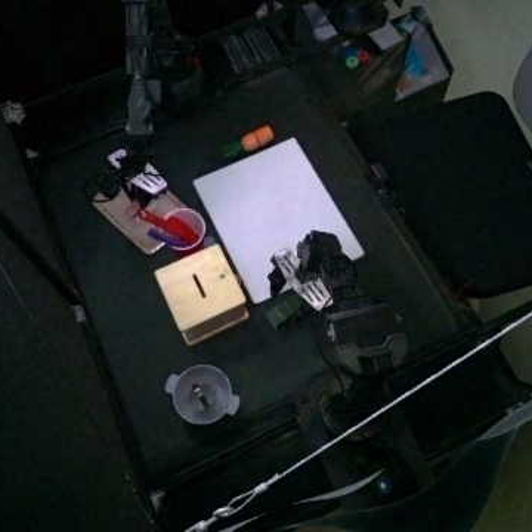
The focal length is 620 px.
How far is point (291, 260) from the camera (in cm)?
123.0
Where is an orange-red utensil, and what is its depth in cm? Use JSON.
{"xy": [178, 225], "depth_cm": 136.1}
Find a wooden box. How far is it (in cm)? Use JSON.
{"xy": [191, 303], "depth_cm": 125.4}
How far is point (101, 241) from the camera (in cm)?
145.4
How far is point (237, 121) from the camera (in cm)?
157.1
